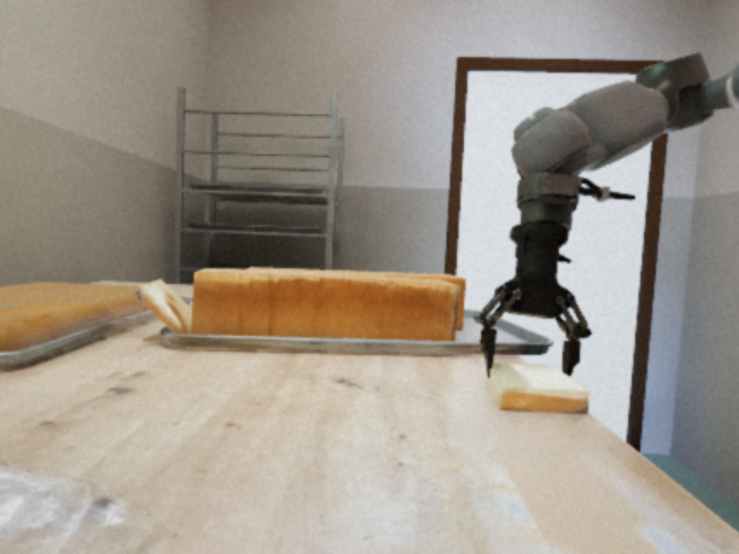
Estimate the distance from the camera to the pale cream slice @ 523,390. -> 54.1cm.
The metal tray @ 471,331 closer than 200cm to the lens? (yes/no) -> Yes.
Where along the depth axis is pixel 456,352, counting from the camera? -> 80.2cm.
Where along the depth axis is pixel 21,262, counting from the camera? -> 129.2cm.
